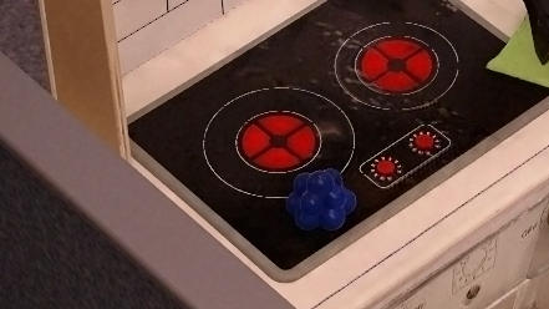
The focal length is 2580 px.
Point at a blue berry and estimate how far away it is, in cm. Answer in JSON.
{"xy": [319, 193], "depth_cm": 175.7}
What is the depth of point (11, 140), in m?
1.514
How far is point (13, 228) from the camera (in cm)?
158.8
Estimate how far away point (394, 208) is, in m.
1.790
